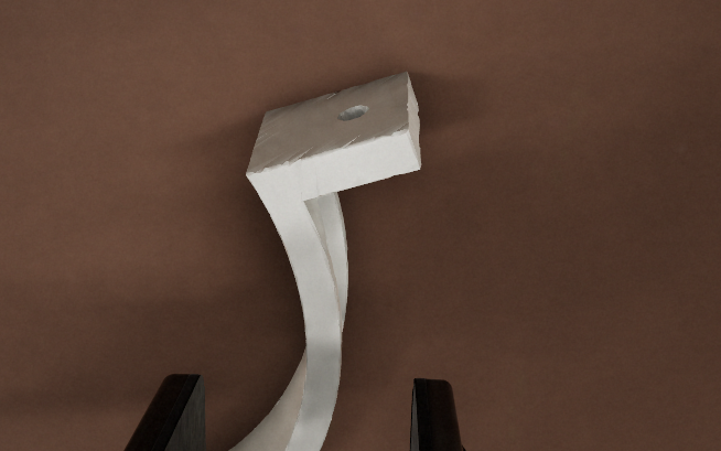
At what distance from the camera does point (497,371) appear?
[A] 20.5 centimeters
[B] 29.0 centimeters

A

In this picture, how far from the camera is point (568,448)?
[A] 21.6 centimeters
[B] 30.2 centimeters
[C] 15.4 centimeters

A

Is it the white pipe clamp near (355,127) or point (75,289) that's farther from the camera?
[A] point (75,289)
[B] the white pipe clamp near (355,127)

A

